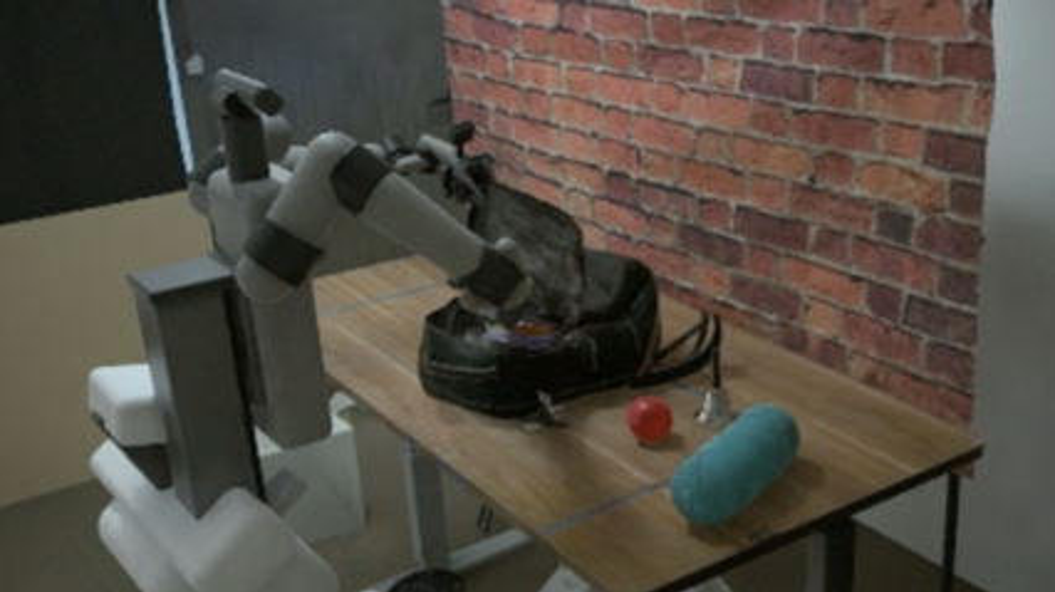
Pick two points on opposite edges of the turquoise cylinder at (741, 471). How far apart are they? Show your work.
Real size ≈ 10.4 cm
Edges: (714, 438), (758, 492)
Size in pixels = sqrt((758 - 714)^2 + (492 - 438)^2) = 70 px
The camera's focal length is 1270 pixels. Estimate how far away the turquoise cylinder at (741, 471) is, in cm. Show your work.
Distance = focal length * real size / size in pixels = 1270 * 10.4 / 70 = 188.7 cm
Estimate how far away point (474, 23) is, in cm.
301.0
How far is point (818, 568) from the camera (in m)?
1.966
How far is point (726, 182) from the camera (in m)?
2.476
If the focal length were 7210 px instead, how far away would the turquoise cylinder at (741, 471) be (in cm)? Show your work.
Distance = focal length * real size / size in pixels = 7210 * 10.4 / 70 = 1071.2 cm
